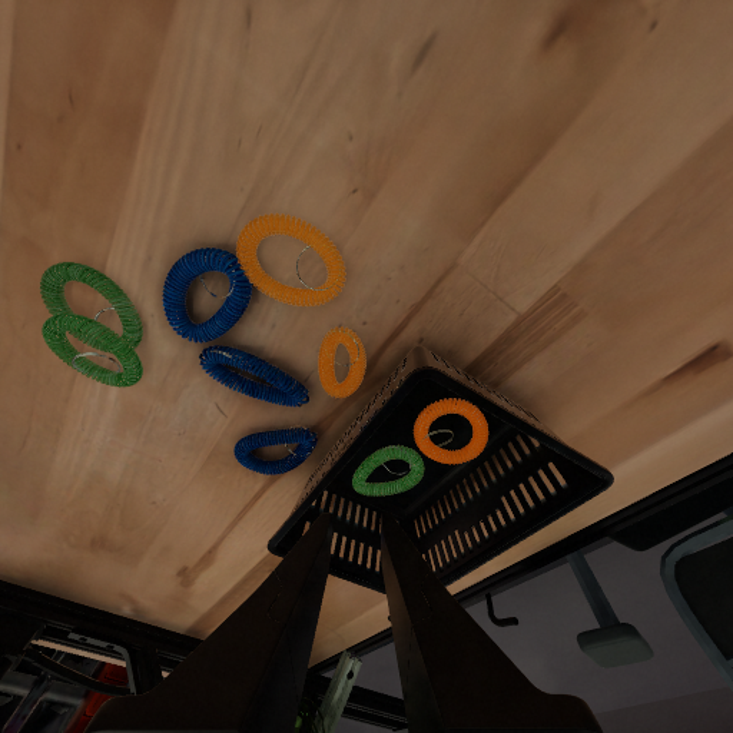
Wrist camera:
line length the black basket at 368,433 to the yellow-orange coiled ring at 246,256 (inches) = 3.9
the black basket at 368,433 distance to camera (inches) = 5.3
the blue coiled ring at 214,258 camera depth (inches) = 5.7
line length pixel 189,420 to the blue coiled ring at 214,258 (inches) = 4.7
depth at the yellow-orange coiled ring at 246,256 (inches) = 5.7
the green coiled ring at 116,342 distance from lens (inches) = 6.4
